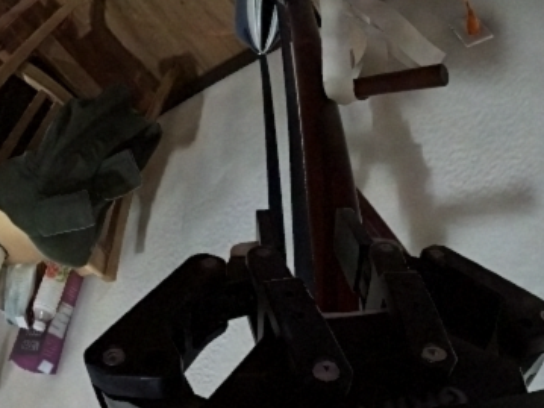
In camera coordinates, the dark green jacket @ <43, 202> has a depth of 0.540 m.
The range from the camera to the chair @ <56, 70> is 0.811 m.
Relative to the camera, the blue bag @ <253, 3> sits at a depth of 0.489 m.
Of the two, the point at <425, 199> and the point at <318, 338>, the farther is the point at <425, 199>.
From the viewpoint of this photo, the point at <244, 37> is 0.595 m away.
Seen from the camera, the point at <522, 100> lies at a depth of 0.535 m.
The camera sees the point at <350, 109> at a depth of 0.772 m.
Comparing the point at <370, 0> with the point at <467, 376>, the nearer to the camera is the point at <467, 376>.
